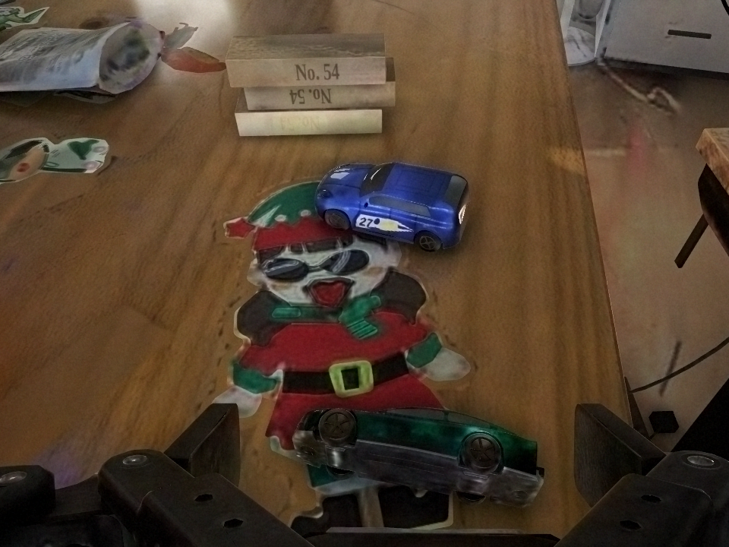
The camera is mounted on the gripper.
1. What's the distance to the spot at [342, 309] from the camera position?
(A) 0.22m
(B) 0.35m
A
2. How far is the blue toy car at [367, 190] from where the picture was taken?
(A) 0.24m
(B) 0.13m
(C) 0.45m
A
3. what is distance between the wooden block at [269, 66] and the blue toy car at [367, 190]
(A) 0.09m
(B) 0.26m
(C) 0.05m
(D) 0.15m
A
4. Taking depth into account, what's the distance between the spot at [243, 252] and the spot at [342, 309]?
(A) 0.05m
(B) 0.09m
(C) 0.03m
A
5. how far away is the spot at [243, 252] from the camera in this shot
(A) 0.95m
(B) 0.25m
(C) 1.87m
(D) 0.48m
B
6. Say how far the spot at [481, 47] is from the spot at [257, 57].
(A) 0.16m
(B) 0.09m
A
